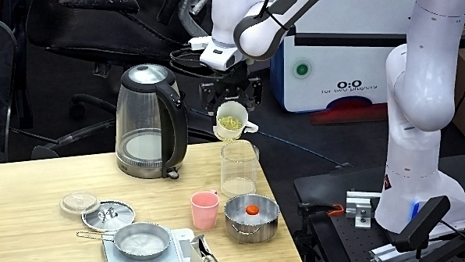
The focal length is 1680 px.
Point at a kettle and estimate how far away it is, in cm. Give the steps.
Pixel: (154, 140)
Endpoints: (151, 64), (151, 179)
Apparent size = 179 - 64 = 115 px
Actual size: about 26.2 cm
Distance = focal length * actual size / apparent size = 1680 * 26.2 / 115 = 382.7 cm
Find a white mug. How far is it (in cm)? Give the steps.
Pixel: (229, 105)
Endpoints: (227, 101), (237, 136)
Apparent size = sqrt((237 - 227)^2 + (136 - 101)^2) = 36 px
Actual size: about 8.2 cm
Distance = focal length * actual size / apparent size = 1680 * 8.2 / 36 = 382.7 cm
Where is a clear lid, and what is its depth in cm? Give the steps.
Pixel: (69, 202)
Endpoints: (59, 202), (100, 202)
Apparent size = 100 - 59 = 41 px
Actual size: about 9.2 cm
Distance = focal length * actual size / apparent size = 1680 * 9.2 / 41 = 377.0 cm
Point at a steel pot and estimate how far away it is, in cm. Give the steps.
Pixel: (246, 233)
Endpoints: (225, 218), (277, 218)
Apparent size = 277 - 225 = 52 px
Actual size: about 11.2 cm
Distance = focal length * actual size / apparent size = 1680 * 11.2 / 52 = 361.8 cm
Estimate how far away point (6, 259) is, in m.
3.575
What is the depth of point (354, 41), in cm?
386.4
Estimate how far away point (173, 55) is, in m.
4.876
